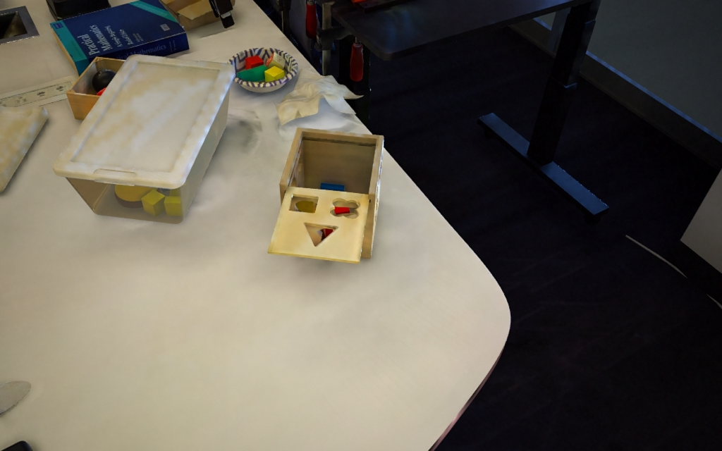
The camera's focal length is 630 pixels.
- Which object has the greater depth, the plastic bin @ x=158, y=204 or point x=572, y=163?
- point x=572, y=163
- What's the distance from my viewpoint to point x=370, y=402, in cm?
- around 83.8 cm
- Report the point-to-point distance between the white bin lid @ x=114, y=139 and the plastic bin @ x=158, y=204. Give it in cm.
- around 13.1 cm
